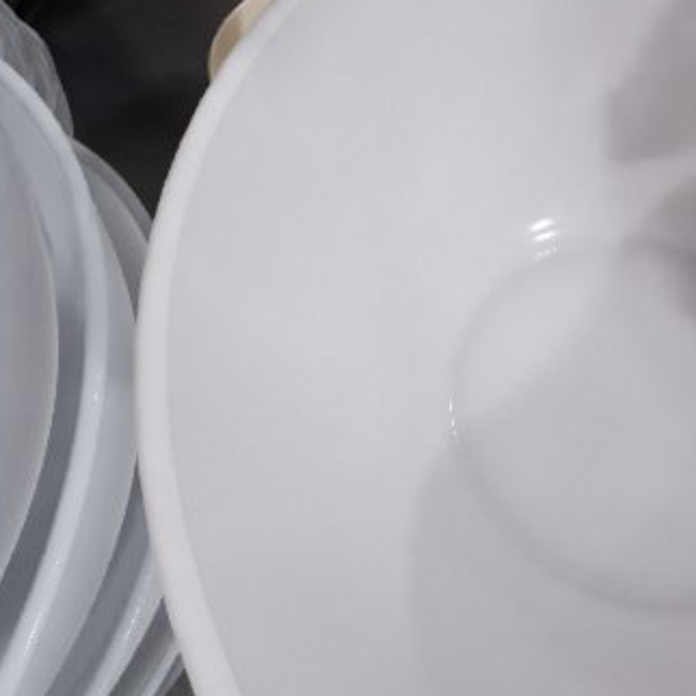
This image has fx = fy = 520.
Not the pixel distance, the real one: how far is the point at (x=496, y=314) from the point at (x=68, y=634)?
7.7 centimeters

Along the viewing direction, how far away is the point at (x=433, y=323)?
7.3 centimeters

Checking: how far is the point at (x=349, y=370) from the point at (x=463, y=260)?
2.7 centimeters

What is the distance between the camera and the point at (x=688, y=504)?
6.5 centimeters

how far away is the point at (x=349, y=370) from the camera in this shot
6.1 centimeters

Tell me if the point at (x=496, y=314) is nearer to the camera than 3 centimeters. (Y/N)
N

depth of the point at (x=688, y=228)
7.3 centimeters

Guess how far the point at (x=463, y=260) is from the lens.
7.5 centimeters

